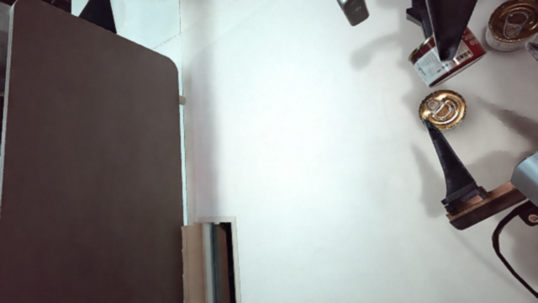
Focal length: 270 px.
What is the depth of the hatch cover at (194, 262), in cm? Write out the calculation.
Real span ~ 7.0 cm
Edge pixels: (182, 263), (213, 262)
Span in pixels = sqrt((213 - 182)**2 + (263 - 262)**2) = 31 px
Depth = focal length * real span / span in pixels = 270 * 7.0 / 31 = 61.0 cm
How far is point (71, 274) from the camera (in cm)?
43.5
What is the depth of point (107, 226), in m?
0.49
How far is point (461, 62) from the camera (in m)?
0.23
